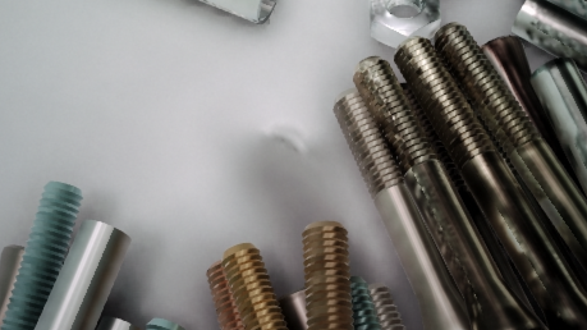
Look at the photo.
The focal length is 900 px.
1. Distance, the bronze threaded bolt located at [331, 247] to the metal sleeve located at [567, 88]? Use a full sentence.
A straight line from the bronze threaded bolt located at [331, 247] to the metal sleeve located at [567, 88] would be 54 mm long.
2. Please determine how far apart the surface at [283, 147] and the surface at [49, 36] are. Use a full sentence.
As the crow flies, the surface at [283, 147] to the surface at [49, 36] is 57 mm.
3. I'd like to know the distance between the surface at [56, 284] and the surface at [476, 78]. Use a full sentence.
As the crow flies, the surface at [56, 284] to the surface at [476, 78] is 83 mm.
